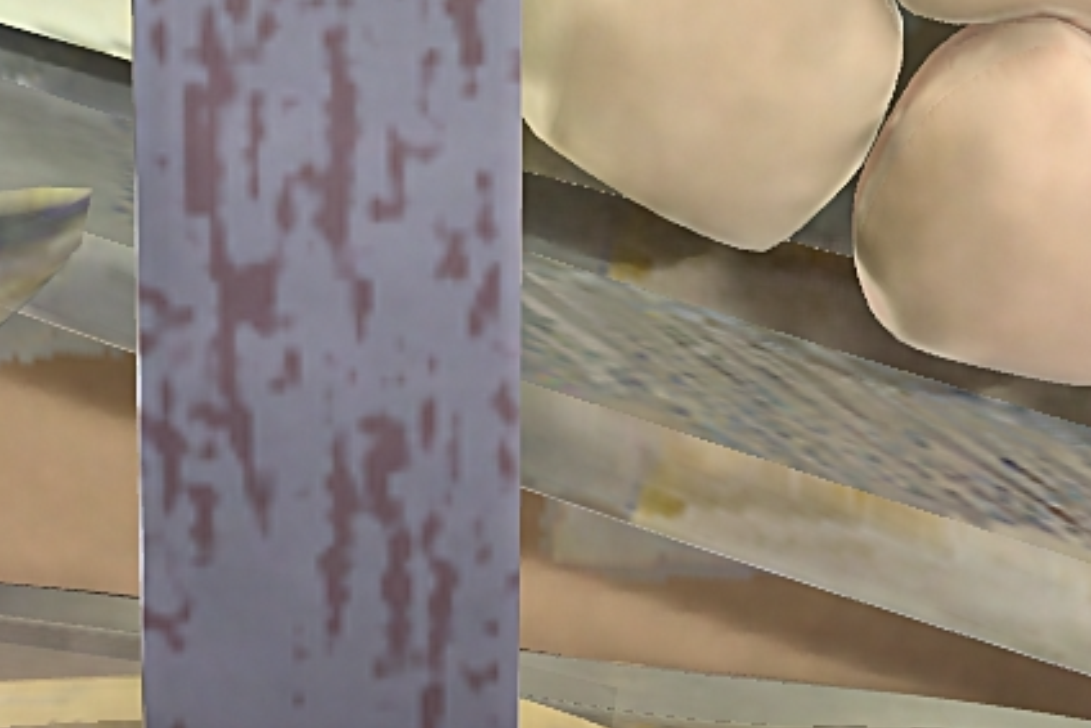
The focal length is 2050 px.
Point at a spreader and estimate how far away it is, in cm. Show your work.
Location: (374, 178)
Edges: (139, 538), (519, 538)
Size in the image = 519 − 139 = 380 px
True size ≈ 2.0 cm
Depth = focal length × true size / size in the image = 2050 × 2.0 / 380 = 10.8 cm
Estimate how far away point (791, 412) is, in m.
0.182
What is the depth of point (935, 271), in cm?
17.4
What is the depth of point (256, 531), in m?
0.106
